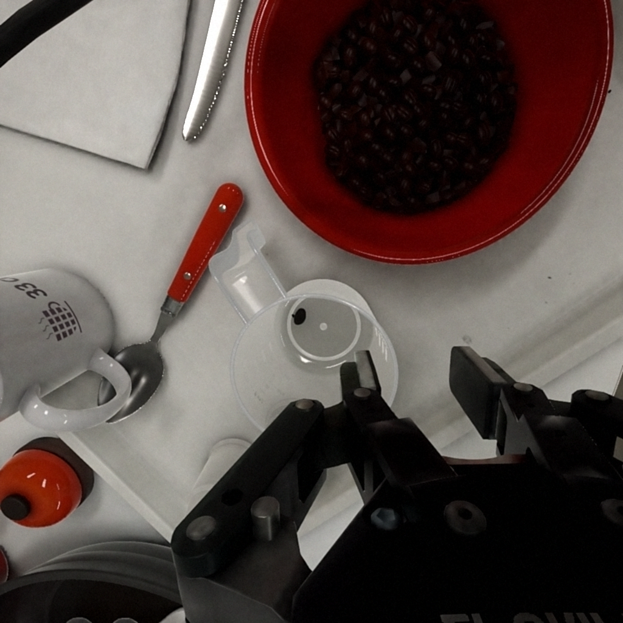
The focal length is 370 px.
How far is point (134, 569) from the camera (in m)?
0.281
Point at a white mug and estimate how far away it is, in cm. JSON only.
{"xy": [52, 325], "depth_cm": 22.1}
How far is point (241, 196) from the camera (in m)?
0.236
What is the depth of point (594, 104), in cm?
16.6
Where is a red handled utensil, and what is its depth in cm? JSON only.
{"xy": [137, 362], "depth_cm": 28.1}
